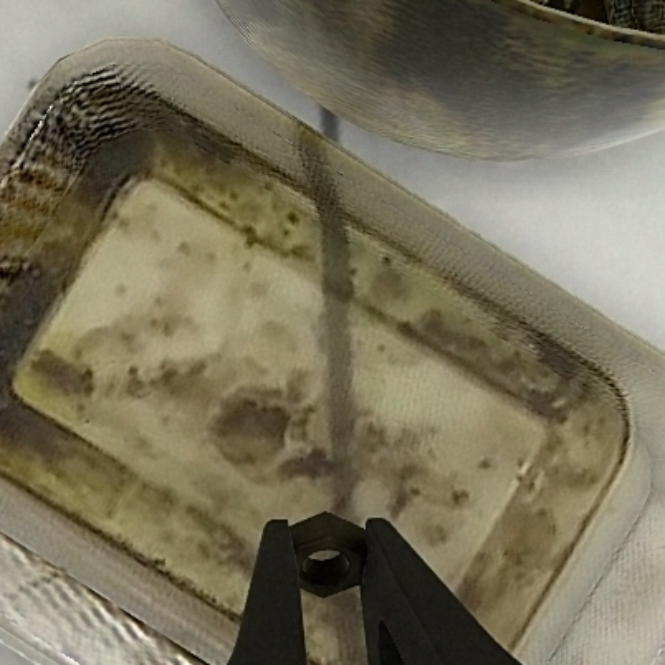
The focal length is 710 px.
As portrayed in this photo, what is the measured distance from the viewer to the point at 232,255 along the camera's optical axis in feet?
0.544

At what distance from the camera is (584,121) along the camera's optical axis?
0.135m

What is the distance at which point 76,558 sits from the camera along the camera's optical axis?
159 mm

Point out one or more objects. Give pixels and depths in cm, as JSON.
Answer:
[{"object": "dark metal nut", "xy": [336, 578], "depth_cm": 11.6}]

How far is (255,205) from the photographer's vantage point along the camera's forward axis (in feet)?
0.547

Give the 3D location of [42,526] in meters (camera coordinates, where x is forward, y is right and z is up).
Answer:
(0.158, -0.068, -0.046)

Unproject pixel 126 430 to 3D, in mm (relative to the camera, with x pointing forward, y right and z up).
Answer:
(161, -48, -23)

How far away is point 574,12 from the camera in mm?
162

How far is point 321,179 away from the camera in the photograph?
0.155 meters

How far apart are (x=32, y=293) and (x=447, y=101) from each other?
9.9cm

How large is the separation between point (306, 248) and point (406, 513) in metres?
0.066

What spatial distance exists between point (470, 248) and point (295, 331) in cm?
4.3

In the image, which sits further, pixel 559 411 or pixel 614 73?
pixel 559 411

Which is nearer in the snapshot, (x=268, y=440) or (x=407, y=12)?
(x=407, y=12)

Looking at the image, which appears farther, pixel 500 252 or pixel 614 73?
pixel 500 252

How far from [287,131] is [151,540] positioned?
9.7 centimetres

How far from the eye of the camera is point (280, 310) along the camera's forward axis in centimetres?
16.7

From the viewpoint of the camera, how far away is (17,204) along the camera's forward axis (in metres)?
0.147
